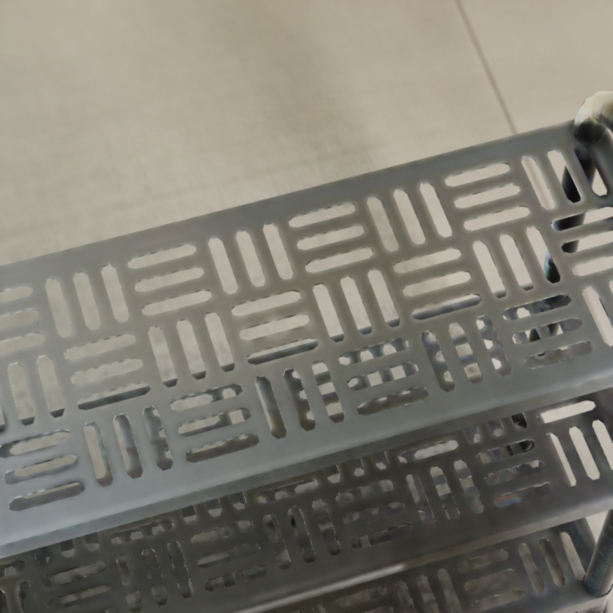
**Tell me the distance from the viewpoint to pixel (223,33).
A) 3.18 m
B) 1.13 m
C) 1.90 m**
C)

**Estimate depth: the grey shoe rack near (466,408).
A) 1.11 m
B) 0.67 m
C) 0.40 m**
A)

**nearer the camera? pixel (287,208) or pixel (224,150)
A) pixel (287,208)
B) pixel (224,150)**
A)

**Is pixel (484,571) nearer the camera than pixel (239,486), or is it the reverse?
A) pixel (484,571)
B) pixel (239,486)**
B)

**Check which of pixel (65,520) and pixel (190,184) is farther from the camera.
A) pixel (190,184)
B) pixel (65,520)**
A)

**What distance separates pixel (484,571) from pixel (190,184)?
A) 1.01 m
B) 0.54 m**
B)

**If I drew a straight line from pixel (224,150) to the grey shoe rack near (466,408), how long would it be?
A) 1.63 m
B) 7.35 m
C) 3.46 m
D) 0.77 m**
D)

